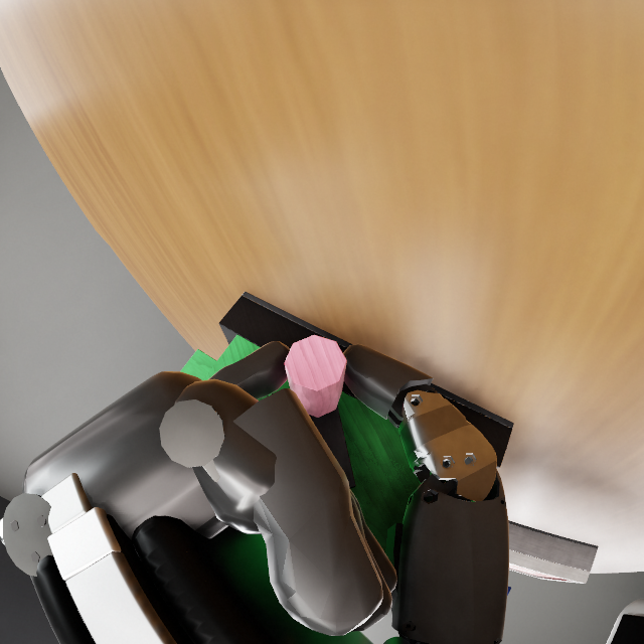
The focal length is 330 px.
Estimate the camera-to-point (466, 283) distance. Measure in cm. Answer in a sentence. Measured from the camera, point (466, 283) is 9 cm away.
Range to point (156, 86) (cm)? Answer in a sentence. The distance between the lens and point (156, 86) is 8 cm.
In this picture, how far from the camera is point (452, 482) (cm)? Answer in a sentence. The range from the camera to point (452, 482) is 8 cm.
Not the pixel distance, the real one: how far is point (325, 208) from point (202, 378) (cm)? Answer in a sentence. The estimated distance from point (202, 378) to point (325, 208) is 9 cm.
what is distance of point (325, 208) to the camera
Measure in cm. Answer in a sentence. From the viewpoint of this photo, point (325, 208) is 10 cm away.
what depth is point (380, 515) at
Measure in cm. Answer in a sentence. The camera is separated from point (380, 515) by 11 cm.
